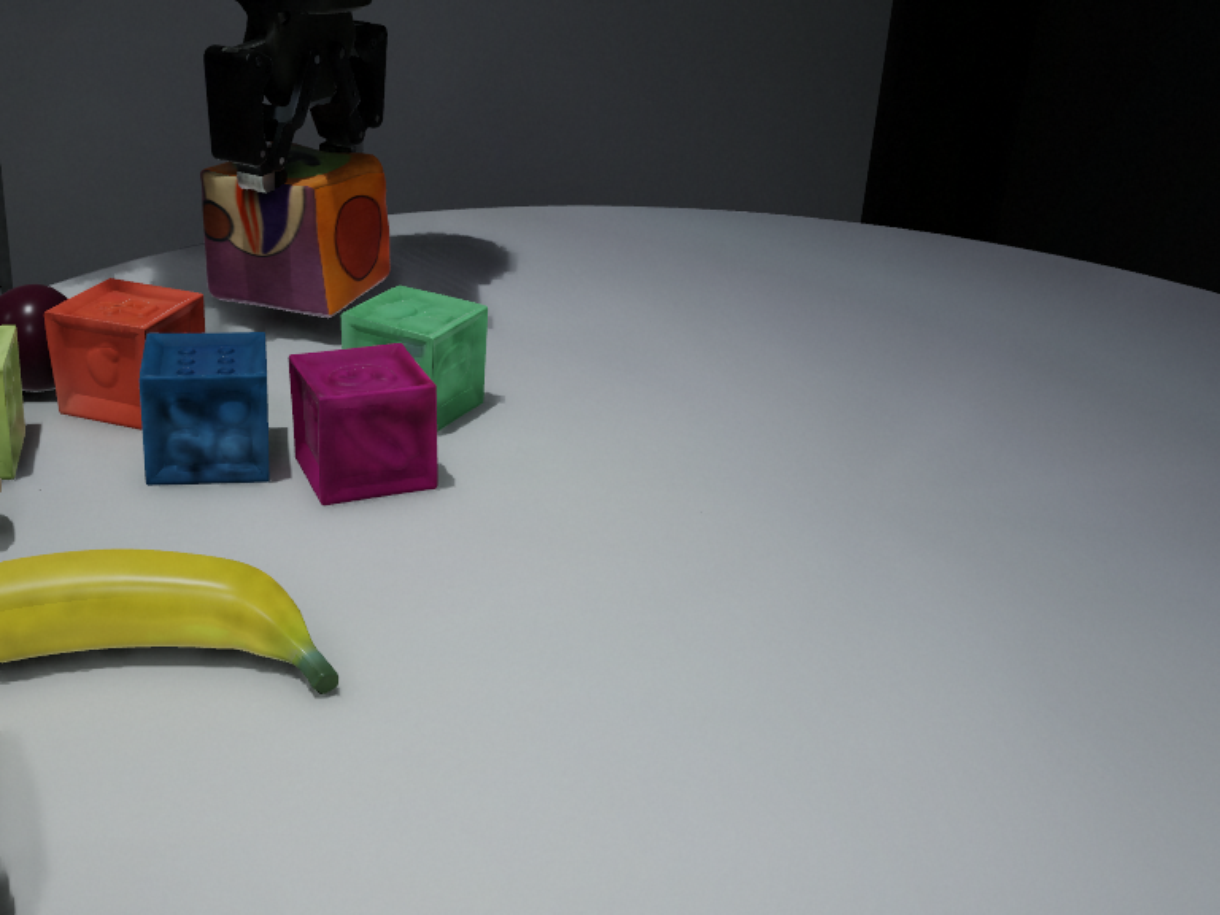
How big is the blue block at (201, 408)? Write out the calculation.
Real span ≈ 5.4 cm
Opposite edges: (141, 410), (268, 407)
Span in pixels = √((268 − 141)² + (410 − 407)²) = 127 px
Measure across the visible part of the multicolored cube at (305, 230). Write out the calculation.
Real span ≈ 10.5 cm
Opposite edges: (203, 236), (389, 226)
Span in pixels = √((389 − 203)² + (236 − 226)²) = 186 px
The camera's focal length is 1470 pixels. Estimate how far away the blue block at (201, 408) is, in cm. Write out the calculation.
Depth = focal length × real span / span in pixels = 1470 × 5.4 / 127 = 62.5 cm
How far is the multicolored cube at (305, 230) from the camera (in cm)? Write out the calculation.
Depth = focal length × real span / span in pixels = 1470 × 10.5 / 186 = 83.0 cm
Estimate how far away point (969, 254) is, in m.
1.091
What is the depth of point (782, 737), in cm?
52.1
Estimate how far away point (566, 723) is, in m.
0.518
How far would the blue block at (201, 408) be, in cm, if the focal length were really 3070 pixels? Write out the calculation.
Depth = focal length × real span / span in pixels = 3070 × 5.4 / 127 = 130.5 cm
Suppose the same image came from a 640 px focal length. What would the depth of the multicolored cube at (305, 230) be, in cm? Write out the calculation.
Depth = focal length × real span / span in pixels = 640 × 10.5 / 186 = 36.1 cm
